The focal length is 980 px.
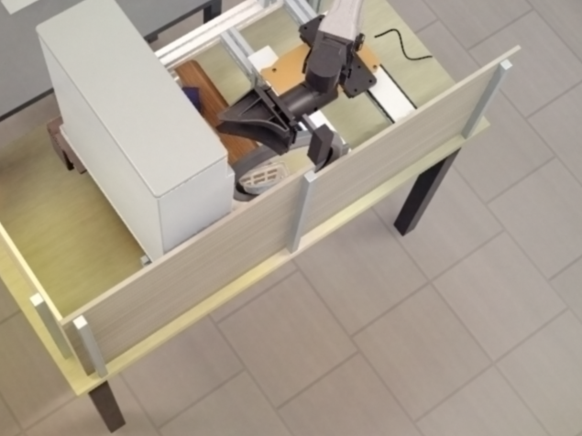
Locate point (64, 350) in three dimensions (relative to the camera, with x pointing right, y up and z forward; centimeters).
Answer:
(-46.3, -27.1, 200.7)

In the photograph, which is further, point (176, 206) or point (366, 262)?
point (366, 262)

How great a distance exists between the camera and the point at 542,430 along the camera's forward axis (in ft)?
9.344

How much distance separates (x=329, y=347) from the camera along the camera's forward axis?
2.884 meters

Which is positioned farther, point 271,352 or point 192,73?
point 271,352

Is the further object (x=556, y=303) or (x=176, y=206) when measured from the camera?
(x=556, y=303)

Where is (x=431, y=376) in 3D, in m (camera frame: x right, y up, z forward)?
(0.410, -0.463, 2.879)

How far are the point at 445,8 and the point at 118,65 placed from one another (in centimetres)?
193.7

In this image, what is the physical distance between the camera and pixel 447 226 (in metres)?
3.054

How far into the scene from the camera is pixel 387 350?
113.99 inches

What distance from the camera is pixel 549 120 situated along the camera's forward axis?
322.0 centimetres

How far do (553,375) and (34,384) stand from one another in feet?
4.942

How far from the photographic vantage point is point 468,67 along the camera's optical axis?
3266 millimetres

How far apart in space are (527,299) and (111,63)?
5.780 feet

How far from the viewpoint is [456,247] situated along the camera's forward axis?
3.031 metres

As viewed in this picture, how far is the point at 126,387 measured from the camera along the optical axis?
279.2 cm

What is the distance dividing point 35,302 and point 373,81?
0.849 metres
